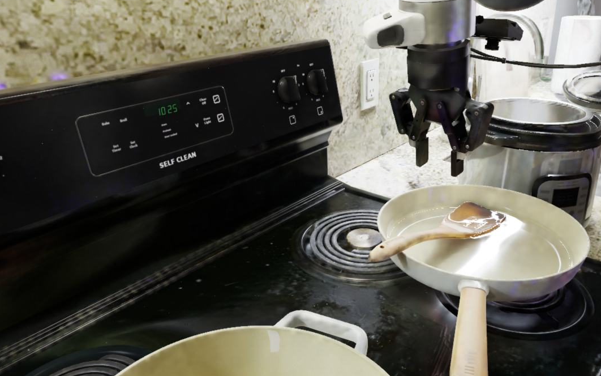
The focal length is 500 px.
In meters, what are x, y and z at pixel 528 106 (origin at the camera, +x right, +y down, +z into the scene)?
(0.465, -0.167, 0.995)

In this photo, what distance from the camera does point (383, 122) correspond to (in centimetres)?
129.8

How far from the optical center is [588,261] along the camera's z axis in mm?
712

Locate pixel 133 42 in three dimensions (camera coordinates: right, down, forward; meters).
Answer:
(-0.244, -0.213, 0.736)

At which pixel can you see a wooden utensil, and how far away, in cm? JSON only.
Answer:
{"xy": [463, 212], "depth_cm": 81.7}

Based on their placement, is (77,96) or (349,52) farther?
(349,52)

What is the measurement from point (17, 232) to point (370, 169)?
829 millimetres

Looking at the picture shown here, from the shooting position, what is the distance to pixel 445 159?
4.263 ft

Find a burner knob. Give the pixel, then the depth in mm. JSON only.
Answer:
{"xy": [289, 95], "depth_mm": 835}

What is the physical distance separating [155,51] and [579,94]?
4.760 ft

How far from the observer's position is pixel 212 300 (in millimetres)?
679

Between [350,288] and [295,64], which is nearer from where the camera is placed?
[350,288]

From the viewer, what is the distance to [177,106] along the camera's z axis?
0.70 meters

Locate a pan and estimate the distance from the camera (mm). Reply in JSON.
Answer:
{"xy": [540, 259], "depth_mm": 683}

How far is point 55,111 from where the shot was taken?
1.915 feet

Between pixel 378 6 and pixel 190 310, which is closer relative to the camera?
pixel 190 310

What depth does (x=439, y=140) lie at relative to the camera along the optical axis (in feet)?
4.64

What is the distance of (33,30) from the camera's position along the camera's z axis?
637 mm

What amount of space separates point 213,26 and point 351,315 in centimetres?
51.6

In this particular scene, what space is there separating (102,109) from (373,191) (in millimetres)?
644

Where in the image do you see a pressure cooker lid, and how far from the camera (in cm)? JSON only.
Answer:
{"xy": [597, 93], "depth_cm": 166.6}
